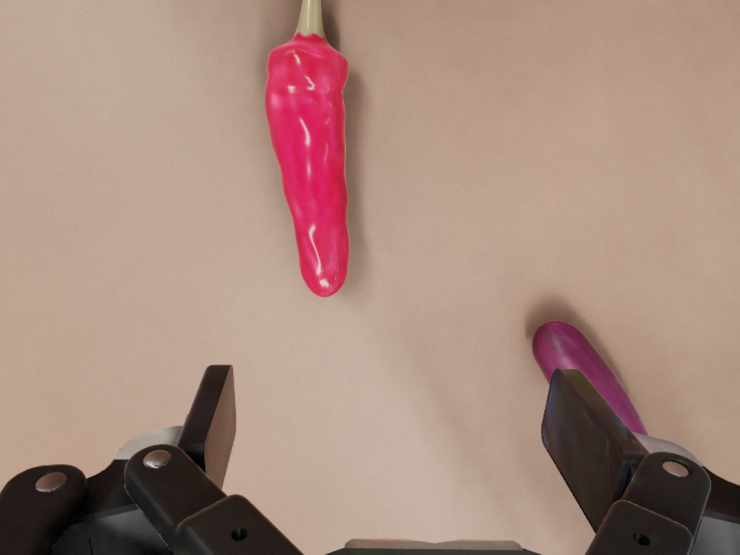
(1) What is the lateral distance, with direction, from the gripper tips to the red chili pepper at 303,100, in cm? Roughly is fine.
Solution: 3 left
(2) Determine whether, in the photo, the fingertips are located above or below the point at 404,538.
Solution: above
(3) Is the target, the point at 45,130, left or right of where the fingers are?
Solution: left
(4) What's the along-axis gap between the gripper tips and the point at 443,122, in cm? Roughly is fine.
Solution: 19
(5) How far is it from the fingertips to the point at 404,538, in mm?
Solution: 306
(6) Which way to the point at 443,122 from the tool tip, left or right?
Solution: right
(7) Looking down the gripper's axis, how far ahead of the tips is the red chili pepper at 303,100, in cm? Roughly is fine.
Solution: 15
